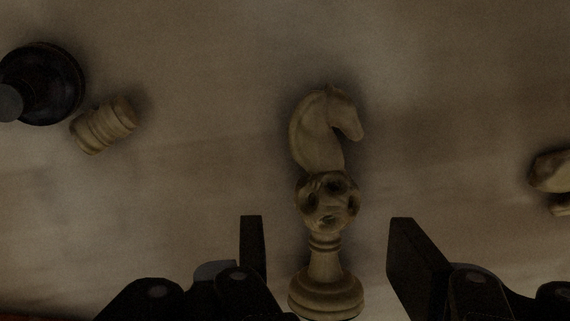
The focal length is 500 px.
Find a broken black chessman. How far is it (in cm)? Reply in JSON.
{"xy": [58, 85], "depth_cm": 17.6}
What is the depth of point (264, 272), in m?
0.13
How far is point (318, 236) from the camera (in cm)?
19.0
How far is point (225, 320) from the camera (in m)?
0.11
